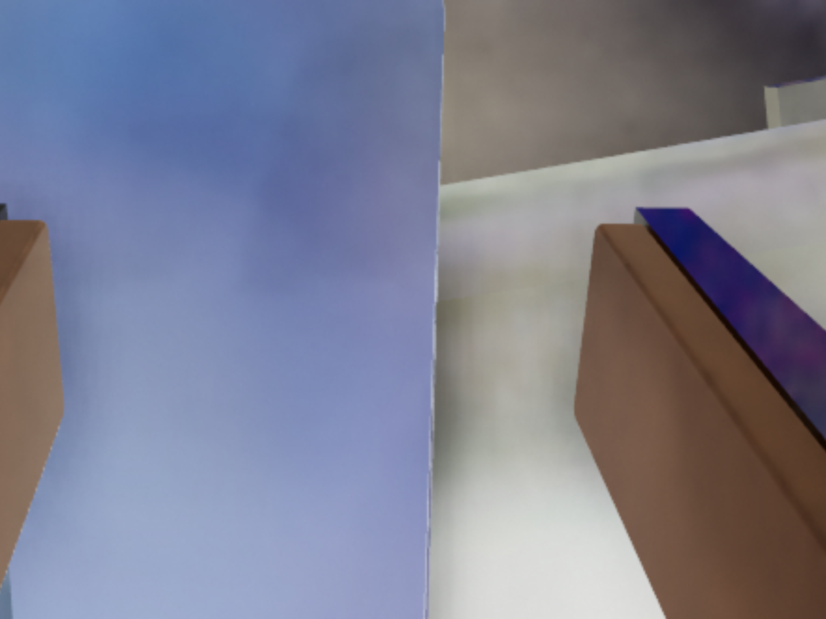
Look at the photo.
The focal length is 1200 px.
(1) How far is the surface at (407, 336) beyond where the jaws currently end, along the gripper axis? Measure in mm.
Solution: Roughly 9 mm.
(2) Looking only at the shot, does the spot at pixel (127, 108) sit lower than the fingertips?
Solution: No.
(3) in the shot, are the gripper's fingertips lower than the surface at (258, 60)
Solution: Yes.
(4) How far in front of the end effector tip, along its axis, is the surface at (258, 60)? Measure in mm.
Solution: 15 mm from the fingertips.
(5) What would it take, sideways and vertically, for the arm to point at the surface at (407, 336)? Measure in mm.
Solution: Translate 7 mm to the right and 5 mm down.
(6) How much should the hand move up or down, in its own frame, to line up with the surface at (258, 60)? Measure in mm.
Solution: Target offset 15 mm up.
